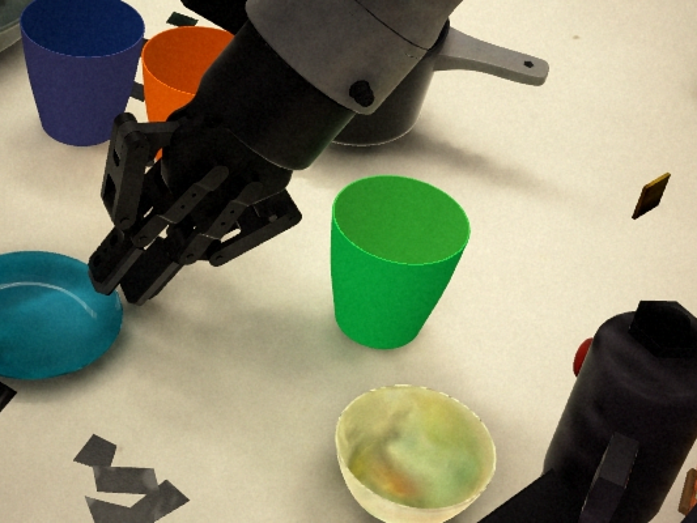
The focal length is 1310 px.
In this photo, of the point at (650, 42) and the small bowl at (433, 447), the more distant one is the point at (650, 42).
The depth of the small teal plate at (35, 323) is 73.1 centimetres.
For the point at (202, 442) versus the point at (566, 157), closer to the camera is the point at (202, 442).
